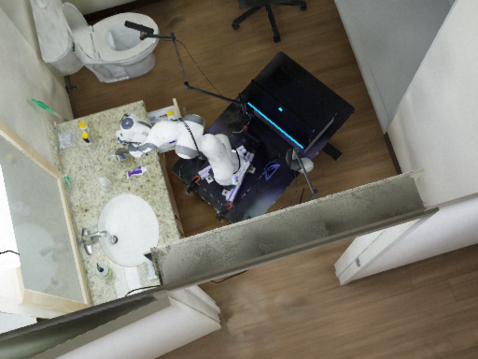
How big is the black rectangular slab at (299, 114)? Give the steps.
Physical size ≈ 45.0 cm
Edge pixels: (261, 84), (321, 131)
Apparent size = √((321 - 261)² + (131 - 84)²) = 76 px
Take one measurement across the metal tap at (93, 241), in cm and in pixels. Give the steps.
Physical size ≈ 17.1 cm
Edge pixels: (85, 251), (105, 229)
Apparent size = √((105 - 85)² + (251 - 229)²) = 30 px
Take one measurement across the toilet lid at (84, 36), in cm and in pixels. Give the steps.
Physical size ≈ 43.8 cm
Edge pixels: (64, 2), (98, 59)
Apparent size = √((98 - 64)² + (59 - 2)²) = 66 px
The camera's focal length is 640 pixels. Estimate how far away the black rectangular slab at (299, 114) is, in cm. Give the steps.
Distance from the camera = focal length · physical size / apparent size = 640 · 45.0 / 76 = 378.9 cm
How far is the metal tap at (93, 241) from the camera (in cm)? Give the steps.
Distance from the camera = focal length · physical size / apparent size = 640 · 17.1 / 30 = 364.8 cm
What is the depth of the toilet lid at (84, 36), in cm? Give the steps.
Distance from the camera = focal length · physical size / apparent size = 640 · 43.8 / 66 = 424.7 cm
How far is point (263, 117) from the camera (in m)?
3.776
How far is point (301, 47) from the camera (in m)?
4.752
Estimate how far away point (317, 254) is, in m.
4.354
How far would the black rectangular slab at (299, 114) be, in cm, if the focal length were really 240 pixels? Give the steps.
Distance from the camera = focal length · physical size / apparent size = 240 · 45.0 / 76 = 142.1 cm
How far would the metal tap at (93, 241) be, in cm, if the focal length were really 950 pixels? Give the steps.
Distance from the camera = focal length · physical size / apparent size = 950 · 17.1 / 30 = 541.5 cm
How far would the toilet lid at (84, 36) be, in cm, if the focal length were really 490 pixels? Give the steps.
Distance from the camera = focal length · physical size / apparent size = 490 · 43.8 / 66 = 325.2 cm
